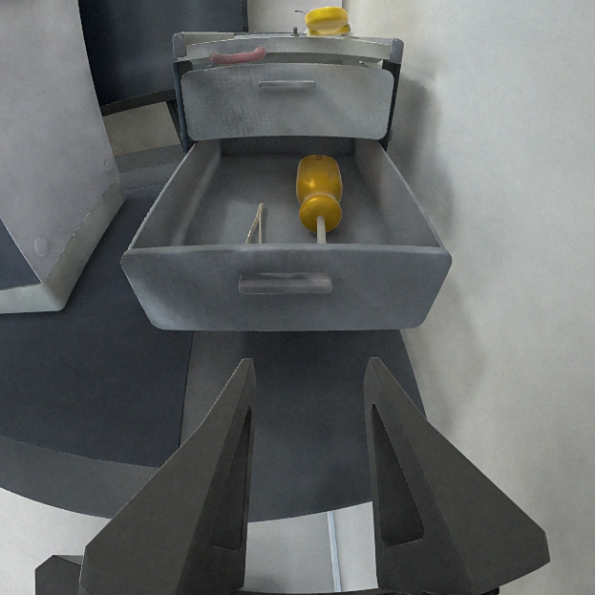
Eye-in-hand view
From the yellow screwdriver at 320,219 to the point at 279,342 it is 3.1 inches.
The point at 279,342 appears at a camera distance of 7.3 inches.
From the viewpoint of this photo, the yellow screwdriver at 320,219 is 5.8 inches away.
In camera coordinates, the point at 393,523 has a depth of 2.9 inches.
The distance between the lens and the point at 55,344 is 6.9 inches.
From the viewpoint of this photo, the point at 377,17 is 7.3 inches away.
